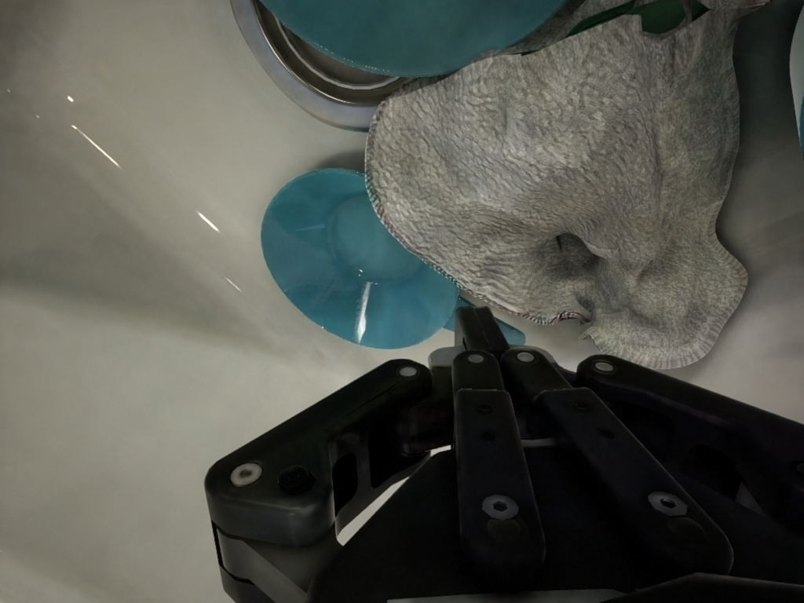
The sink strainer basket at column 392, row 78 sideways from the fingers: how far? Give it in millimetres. 27 mm to the left
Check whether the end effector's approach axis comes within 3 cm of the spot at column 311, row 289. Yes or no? no
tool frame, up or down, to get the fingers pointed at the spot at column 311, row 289 down
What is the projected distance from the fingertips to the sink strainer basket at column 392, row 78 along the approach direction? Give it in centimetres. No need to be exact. 8 cm
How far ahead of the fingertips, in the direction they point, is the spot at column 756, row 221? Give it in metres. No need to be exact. 0.03 m
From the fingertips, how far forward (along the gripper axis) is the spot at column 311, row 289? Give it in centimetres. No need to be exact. 10 cm
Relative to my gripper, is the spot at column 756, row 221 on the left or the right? right
